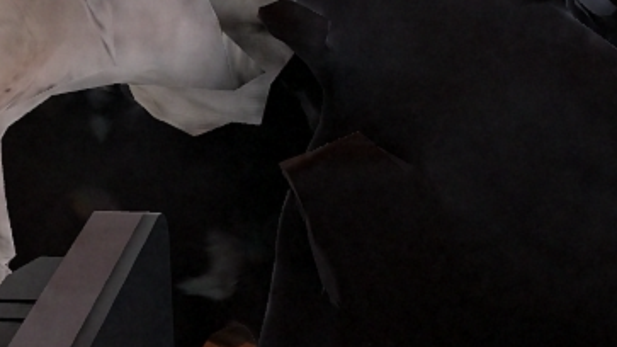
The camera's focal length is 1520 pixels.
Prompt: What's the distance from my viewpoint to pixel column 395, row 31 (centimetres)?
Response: Around 17.1 cm.

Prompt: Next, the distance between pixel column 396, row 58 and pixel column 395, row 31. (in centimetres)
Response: Around 0.4 cm.

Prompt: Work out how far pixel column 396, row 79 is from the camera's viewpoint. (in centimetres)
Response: Around 16.8 cm.

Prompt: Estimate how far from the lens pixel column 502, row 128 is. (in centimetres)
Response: Around 16.4 cm.

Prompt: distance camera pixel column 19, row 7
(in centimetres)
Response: Around 17.8 cm.

